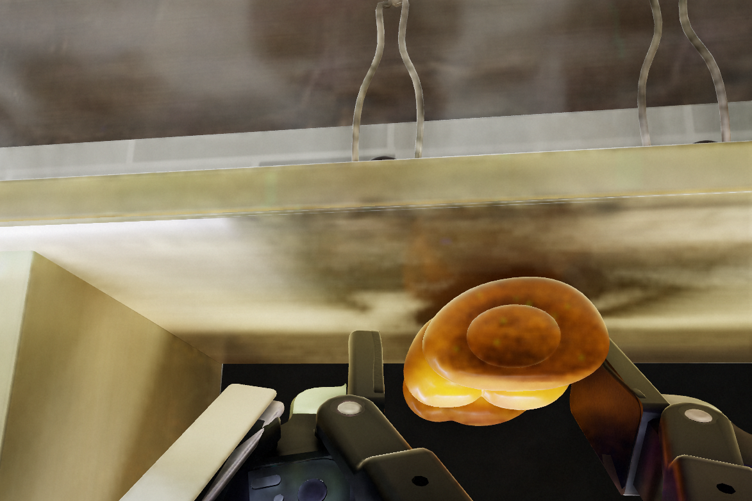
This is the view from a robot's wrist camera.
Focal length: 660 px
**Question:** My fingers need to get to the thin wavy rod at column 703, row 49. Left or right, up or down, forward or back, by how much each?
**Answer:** 8 cm to the right; 7 cm up; 8 cm forward

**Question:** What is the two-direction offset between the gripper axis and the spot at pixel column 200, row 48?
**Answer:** 11 cm to the left; 7 cm up

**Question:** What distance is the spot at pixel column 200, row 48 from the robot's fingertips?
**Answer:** 23 cm

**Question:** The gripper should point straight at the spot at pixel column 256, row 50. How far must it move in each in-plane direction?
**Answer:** 8 cm to the left; 7 cm up

